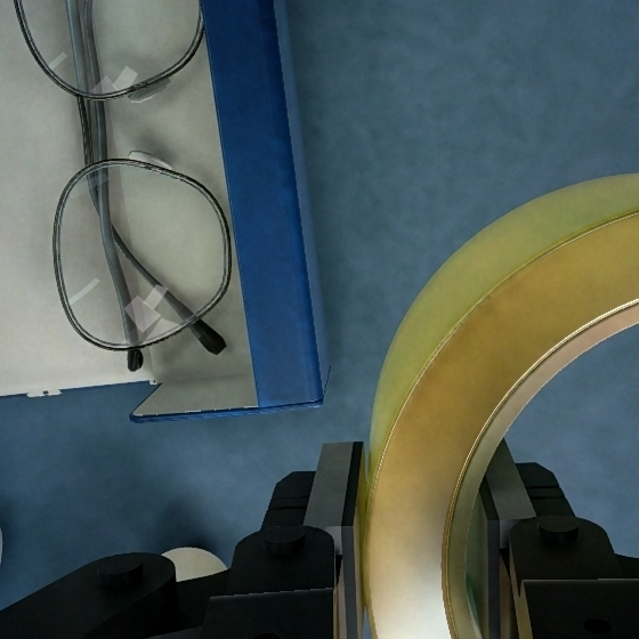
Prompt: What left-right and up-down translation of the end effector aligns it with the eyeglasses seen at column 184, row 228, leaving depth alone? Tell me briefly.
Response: 62 millimeters left and 34 millimeters up, then it's aligned.

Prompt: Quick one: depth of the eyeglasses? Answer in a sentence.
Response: The depth is 262 millimeters.

